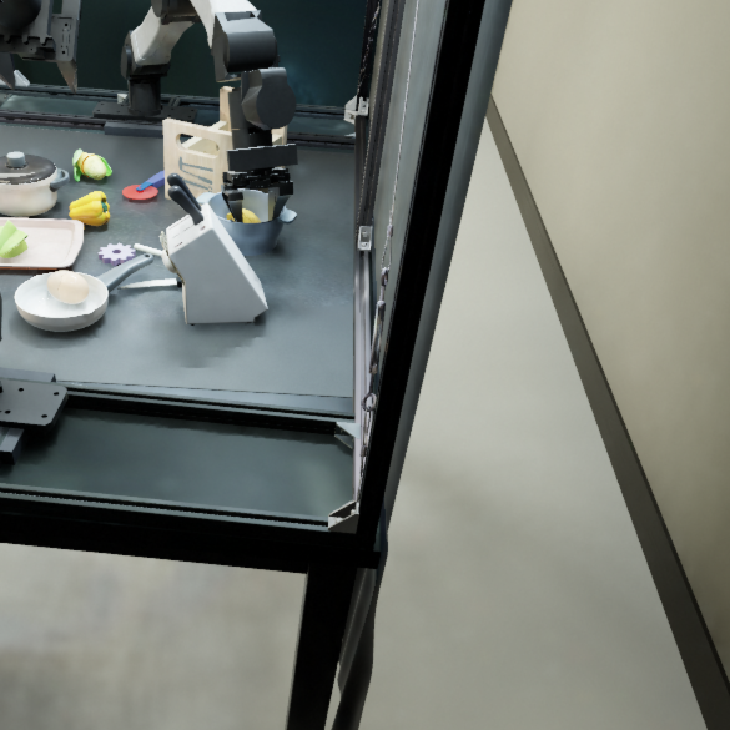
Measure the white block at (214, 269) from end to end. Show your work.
Physical size ≈ 13.4 cm
Edges: (202, 220), (228, 322)
Apparent size = √((228 - 202)² + (322 - 220)²) = 105 px
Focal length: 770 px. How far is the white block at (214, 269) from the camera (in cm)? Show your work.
Distance from the camera = focal length · physical size / apparent size = 770 · 13.4 / 105 = 98.3 cm
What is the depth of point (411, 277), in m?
0.555
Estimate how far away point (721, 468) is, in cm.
151.7
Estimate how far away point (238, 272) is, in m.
0.967
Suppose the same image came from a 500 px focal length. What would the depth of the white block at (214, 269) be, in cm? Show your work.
Distance from the camera = focal length · physical size / apparent size = 500 · 13.4 / 105 = 63.8 cm
